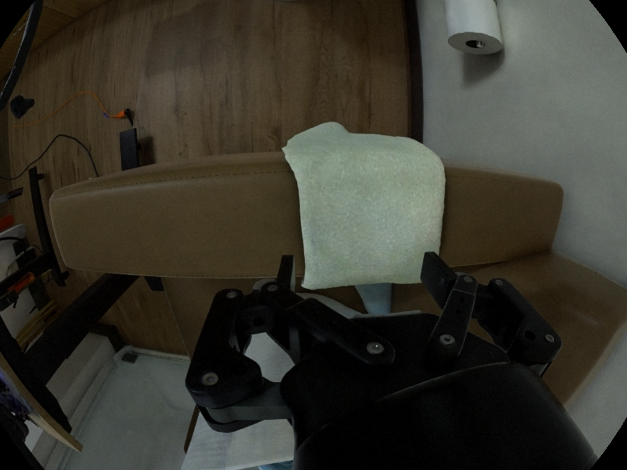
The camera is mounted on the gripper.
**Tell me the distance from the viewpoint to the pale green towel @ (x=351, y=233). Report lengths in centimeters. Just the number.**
20.2

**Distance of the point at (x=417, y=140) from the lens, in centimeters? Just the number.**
78.5

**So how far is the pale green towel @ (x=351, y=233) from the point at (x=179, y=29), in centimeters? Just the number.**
104.7

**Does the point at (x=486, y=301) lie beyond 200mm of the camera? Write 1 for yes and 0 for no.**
0

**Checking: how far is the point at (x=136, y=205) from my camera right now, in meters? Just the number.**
0.190

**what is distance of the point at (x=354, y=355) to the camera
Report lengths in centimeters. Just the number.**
6.8

